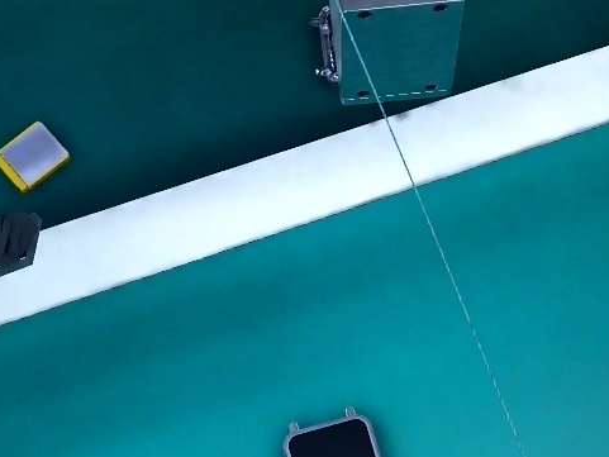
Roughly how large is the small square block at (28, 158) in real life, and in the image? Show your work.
True size ≈ 2.8 cm
Edges: (7, 175), (55, 138)
Size in pixels = √((55 - 7)² + (175 - 138)²) = 61 px
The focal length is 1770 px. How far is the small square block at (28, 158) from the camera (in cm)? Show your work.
Distance from the camera = focal length · true size / size in pixels = 1770 · 2.8 / 61 = 81.2 cm
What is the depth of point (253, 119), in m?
0.824
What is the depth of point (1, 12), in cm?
83.8
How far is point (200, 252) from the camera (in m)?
0.800
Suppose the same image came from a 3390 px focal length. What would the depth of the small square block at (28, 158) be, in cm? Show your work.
Distance from the camera = focal length · true size / size in pixels = 3390 · 2.8 / 61 = 155.6 cm
